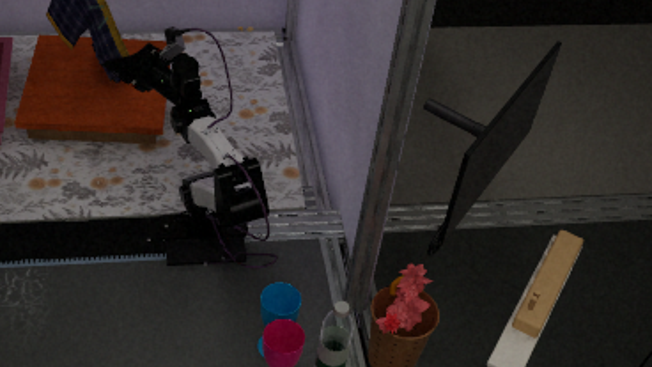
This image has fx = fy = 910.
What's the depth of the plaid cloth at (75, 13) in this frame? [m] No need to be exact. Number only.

2.2

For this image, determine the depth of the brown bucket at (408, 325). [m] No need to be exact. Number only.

1.8

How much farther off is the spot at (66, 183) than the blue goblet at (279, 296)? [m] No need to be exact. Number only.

0.3

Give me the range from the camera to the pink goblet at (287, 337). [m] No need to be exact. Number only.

1.8

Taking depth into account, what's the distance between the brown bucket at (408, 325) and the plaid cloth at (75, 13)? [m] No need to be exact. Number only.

1.1

